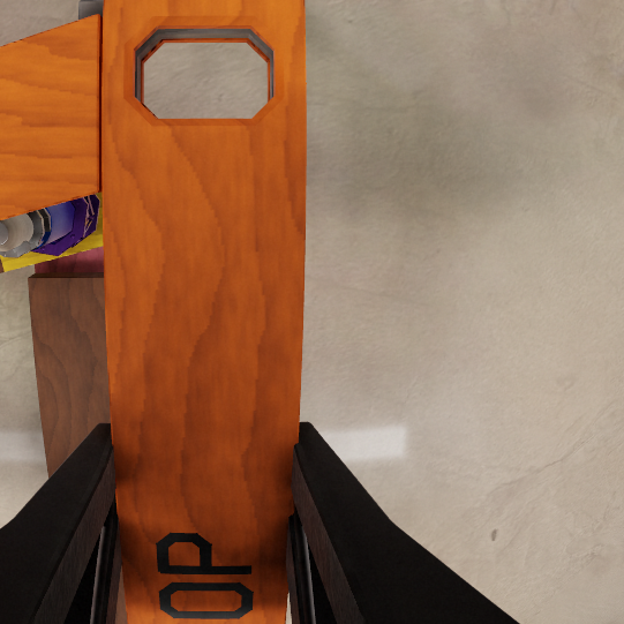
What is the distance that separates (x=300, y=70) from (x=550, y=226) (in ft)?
0.523

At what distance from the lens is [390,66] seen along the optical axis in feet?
0.617

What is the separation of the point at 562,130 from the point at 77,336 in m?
0.183

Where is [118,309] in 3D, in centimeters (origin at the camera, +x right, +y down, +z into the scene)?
(-2.9, 0.0, 8.6)

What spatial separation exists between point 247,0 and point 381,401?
6.40 inches

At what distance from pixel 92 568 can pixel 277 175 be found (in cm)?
7.0

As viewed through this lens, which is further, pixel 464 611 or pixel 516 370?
pixel 516 370

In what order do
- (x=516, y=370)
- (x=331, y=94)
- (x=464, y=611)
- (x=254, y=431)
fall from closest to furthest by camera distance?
(x=464, y=611) < (x=254, y=431) < (x=331, y=94) < (x=516, y=370)

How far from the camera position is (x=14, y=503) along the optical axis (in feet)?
0.670

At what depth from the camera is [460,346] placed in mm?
217

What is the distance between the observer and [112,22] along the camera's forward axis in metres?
0.075

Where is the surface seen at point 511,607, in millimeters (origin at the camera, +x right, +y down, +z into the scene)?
(99, 143, 257)

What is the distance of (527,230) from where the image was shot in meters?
0.211

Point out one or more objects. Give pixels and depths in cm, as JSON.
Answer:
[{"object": "bar", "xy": [204, 316], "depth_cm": 8.8}]

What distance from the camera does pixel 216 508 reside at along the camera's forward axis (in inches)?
3.83

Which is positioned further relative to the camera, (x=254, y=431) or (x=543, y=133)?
(x=543, y=133)

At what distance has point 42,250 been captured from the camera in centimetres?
14.2

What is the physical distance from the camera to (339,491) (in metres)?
0.082
